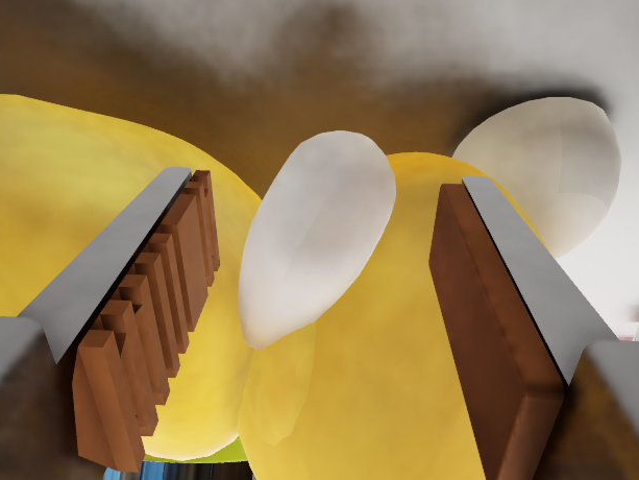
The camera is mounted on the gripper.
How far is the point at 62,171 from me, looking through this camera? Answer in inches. 3.0 inches
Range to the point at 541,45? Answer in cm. 9.4 centimetres
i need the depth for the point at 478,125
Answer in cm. 12.0 centimetres
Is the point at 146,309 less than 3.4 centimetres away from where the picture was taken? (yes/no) no
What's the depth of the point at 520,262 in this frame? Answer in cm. 5.1 centimetres
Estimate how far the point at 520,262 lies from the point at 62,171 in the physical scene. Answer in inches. 2.6 inches
